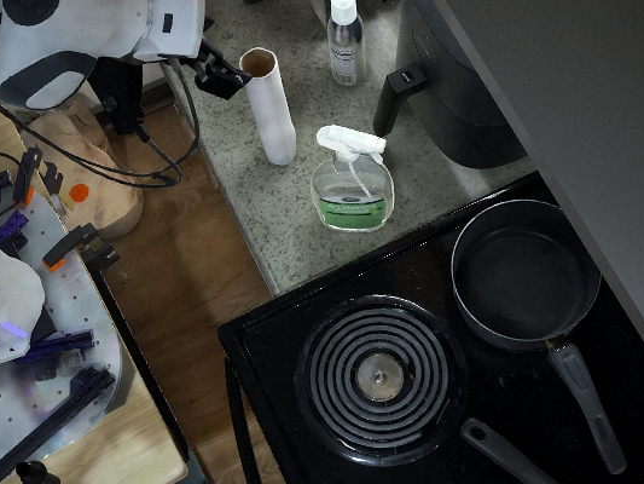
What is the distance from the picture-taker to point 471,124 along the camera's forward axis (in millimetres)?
1487

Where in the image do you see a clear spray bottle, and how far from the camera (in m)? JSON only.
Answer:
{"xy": [348, 185], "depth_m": 1.466}

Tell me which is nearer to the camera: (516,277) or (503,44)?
(503,44)

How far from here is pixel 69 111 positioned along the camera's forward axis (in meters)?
2.398

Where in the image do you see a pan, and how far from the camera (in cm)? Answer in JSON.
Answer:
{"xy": [494, 441], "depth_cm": 134.3}

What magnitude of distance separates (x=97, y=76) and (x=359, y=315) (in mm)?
502

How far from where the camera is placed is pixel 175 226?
8.419ft

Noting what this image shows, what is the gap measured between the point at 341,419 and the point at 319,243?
28.1 cm

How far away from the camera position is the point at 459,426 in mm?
1453

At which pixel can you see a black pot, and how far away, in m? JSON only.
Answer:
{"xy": [527, 274], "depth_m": 1.500}

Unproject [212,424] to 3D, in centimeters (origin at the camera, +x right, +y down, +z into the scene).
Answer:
(-24.4, 40.3, 240.2)

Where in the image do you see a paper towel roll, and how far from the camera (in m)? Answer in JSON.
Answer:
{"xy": [262, 104], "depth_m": 1.460}

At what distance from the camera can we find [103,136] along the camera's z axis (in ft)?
8.037

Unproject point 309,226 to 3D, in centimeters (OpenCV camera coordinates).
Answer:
(-1.8, -2.2, 161.6)

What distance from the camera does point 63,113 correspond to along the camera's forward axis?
2340mm

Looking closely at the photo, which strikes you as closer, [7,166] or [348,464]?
[348,464]

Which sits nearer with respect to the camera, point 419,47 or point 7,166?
point 419,47

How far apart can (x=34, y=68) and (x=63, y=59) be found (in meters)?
0.031

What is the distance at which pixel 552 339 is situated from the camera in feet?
4.570

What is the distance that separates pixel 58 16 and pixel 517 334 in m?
0.756

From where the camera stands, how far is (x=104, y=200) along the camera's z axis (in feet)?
7.513
